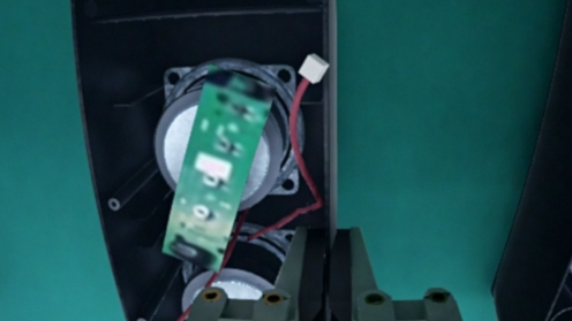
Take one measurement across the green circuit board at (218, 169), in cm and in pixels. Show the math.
Real span ≈ 2.6 cm
Opposite edges: (183, 158), (246, 178)
Span in pixels = √((246 - 183)² + (178 - 158)²) = 66 px
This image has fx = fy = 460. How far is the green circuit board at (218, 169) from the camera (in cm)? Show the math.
Depth = focal length × real span / span in pixels = 460 × 2.6 / 66 = 18.1 cm
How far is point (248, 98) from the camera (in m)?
0.163
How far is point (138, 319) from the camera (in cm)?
17.9
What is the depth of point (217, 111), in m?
0.164
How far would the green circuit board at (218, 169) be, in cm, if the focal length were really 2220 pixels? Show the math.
Depth = focal length × real span / span in pixels = 2220 × 2.6 / 66 = 87.5 cm
